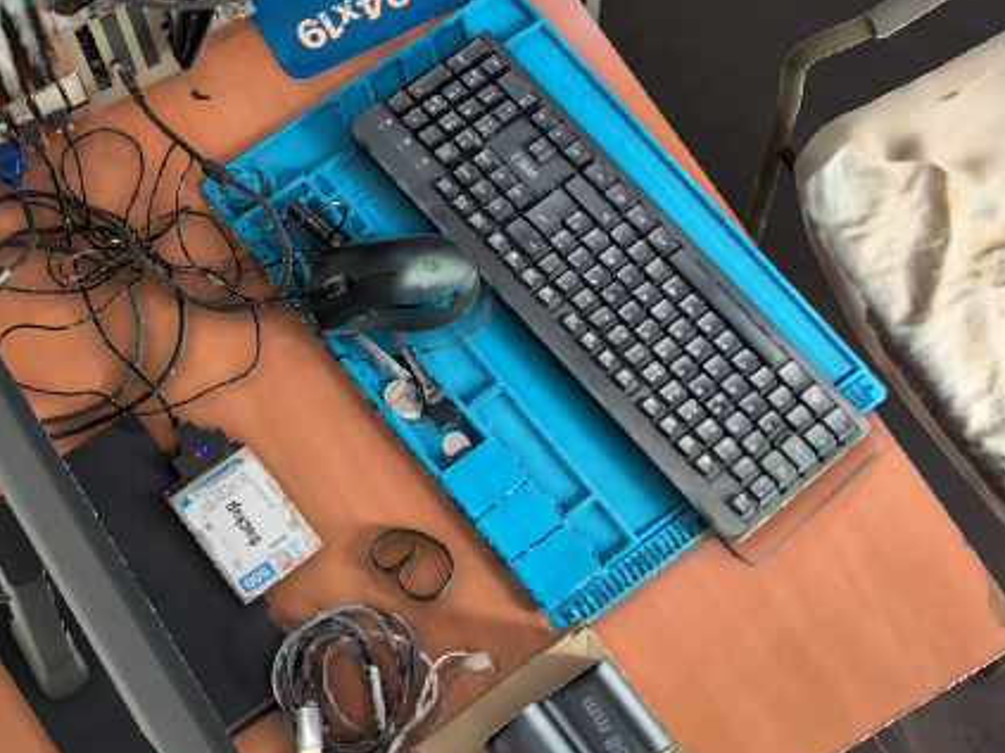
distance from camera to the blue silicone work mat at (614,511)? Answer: Roughly 4.0 ft from the viewpoint.
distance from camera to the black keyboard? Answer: Roughly 4.1 ft from the viewpoint.
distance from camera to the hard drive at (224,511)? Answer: Roughly 4.0 ft from the viewpoint.
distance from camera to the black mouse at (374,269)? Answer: Roughly 4.1 ft from the viewpoint.
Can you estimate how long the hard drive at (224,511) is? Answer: 0.4 ft end to end.
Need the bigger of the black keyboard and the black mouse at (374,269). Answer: It's the black keyboard.
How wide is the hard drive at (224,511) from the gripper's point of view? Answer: About 0.2 ft across.
